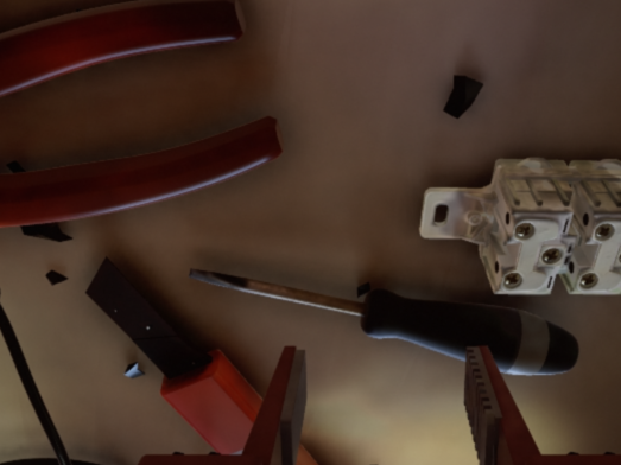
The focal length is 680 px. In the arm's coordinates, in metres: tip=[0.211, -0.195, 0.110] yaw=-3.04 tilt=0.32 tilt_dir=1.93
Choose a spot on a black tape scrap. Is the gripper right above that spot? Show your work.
Black tape scrap: pixel (51, 234)
Where the gripper would land: (378, 323)
Gap right in the picture ≈ -0.108 m
Gap up in the picture ≈ 0.033 m
Picture right, in the arm's axes = (cos(yaw), sin(yaw)) = (cos(-3.04), sin(-3.04)) = (-0.995, -0.101)
Picture up, in the arm's axes = (-sin(yaw), cos(yaw)) = (0.101, -0.995)
Move = gap right × picture right + gap up × picture up = -0.108 × (-0.995, -0.101) + 0.033 × (0.101, -0.995) = (0.111, -0.022) m
Target = tip + move = (0.211, -0.195) + (0.111, -0.022) = (0.322, -0.217) m
Length of the move = √(0.111² + (-0.022)²) = 0.113 m
Lined up (within 0.02 m)? 0.113 ≥ 0.02, so no
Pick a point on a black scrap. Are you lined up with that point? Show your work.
Black scrap: pixel (454, 108)
Where the gripper would land: (378, 323)
Gap right in the picture ≈ 0.024 m
Gap up in the picture ≈ 0.074 m
Picture right, in the arm's axes = (cos(yaw), sin(yaw)) = (cos(-3.04), sin(-3.04)) = (-0.995, -0.101)
Picture up, in the arm's axes = (-sin(yaw), cos(yaw)) = (0.101, -0.995)
Move = gap right × picture right + gap up × picture up = 0.024 × (-0.995, -0.101) + 0.074 × (0.101, -0.995) = (-0.016, -0.076) m
Target = tip + move = (0.211, -0.195) + (-0.016, -0.076) = (0.195, -0.271) m
Length of the move = √((-0.016)² + (-0.076)²) = 0.078 m
Lined up (within 0.02 m)? 0.078 ≥ 0.02, so no
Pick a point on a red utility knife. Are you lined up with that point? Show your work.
Red utility knife: pixel (229, 420)
Where the gripper would land: (378, 323)
Gap right in the picture ≈ -0.058 m
Gap up in the picture ≈ -0.049 m
Picture right, in the arm's axes = (cos(yaw), sin(yaw)) = (cos(-3.04), sin(-3.04)) = (-0.995, -0.101)
Picture up, in the arm's axes = (-sin(yaw), cos(yaw)) = (0.101, -0.995)
Move = gap right × picture right + gap up × picture up = -0.058 × (-0.995, -0.101) + (-0.049) × (0.101, -0.995) = (0.053, 0.055) m
Target = tip + move = (0.211, -0.195) + (0.053, 0.055) = (0.264, -0.140) m
Length of the move = √(0.053² + 0.055²) = 0.076 m
Lined up (within 0.02 m)? 0.076 ≥ 0.02, so no
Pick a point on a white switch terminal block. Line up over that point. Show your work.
White switch terminal block: pixel (588, 239)
Where the gripper would land: (378, 323)
Gap right in the picture ≈ 0.063 m
Gap up in the picture ≈ 0.041 m
Picture right, in the arm's axes = (cos(yaw), sin(yaw)) = (cos(-3.04), sin(-3.04)) = (-0.995, -0.101)
Picture up, in the arm's axes = (-sin(yaw), cos(yaw)) = (0.101, -0.995)
Move = gap right × picture right + gap up × picture up = 0.063 × (-0.995, -0.101) + 0.041 × (0.101, -0.995) = (-0.059, -0.047) m
Target = tip + move = (0.211, -0.195) + (-0.059, -0.047) = (0.152, -0.242) m
Length of the move = √((-0.059)² + (-0.047)²) = 0.075 m
Lined up before moving (within 0.02 m)? 0.075 ≥ 0.02, so no
